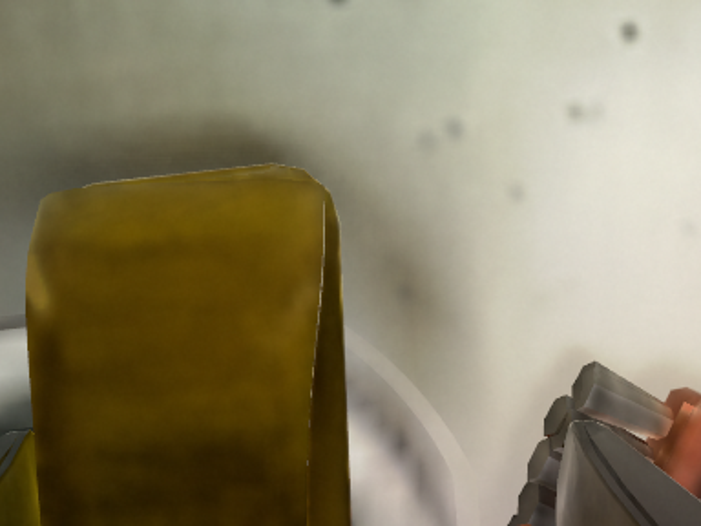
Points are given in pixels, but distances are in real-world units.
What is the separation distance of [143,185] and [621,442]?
0.202ft

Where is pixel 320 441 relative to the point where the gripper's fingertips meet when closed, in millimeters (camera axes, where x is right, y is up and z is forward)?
(2, 3, 4)

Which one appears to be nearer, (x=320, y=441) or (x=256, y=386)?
(x=256, y=386)

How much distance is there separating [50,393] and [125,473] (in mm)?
11

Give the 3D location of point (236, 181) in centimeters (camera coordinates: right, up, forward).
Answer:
(-1.3, 1.0, 10.1)

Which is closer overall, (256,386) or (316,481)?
(256,386)

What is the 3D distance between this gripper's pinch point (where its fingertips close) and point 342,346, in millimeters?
16

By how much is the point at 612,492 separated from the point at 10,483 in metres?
0.061

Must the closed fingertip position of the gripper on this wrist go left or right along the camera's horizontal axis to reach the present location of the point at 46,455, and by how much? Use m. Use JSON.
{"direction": "left", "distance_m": 0.024}

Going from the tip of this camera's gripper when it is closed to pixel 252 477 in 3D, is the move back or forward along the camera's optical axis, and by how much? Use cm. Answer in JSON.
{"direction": "back", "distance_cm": 1.8}

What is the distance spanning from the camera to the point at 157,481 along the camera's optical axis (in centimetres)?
8.3

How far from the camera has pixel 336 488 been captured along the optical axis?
0.348 feet

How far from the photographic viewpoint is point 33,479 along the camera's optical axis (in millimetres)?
97

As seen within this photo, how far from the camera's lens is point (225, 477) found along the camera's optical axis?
0.083m

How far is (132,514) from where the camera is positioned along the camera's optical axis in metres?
0.082

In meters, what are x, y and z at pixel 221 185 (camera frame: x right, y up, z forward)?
(-0.015, 0.009, 0.100)

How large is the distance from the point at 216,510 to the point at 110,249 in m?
0.030

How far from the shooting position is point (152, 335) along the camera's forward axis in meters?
0.086

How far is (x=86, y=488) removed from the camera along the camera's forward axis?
8.2cm

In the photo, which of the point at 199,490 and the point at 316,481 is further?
the point at 316,481

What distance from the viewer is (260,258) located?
9.1 cm

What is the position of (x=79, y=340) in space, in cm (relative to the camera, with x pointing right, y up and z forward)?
(-2.7, -0.8, 8.6)

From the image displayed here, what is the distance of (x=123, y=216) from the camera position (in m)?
0.095

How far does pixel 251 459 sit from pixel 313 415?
0.022m
